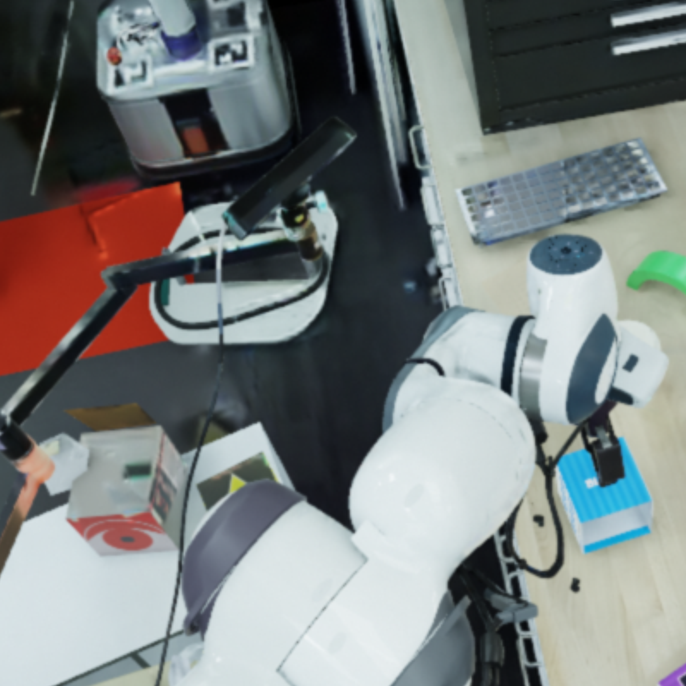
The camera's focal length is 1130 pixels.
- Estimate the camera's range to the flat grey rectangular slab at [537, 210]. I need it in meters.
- About 1.70 metres.
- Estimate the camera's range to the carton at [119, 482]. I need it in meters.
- About 1.75 metres.
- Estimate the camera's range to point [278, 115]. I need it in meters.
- About 3.06 metres.
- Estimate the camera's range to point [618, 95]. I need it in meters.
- About 1.77 metres.
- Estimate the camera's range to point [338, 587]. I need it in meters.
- About 0.74 metres.
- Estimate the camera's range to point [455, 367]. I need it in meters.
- About 1.06 metres.
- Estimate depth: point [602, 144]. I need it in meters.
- About 1.77 metres.
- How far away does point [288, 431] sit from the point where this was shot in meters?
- About 2.63 metres.
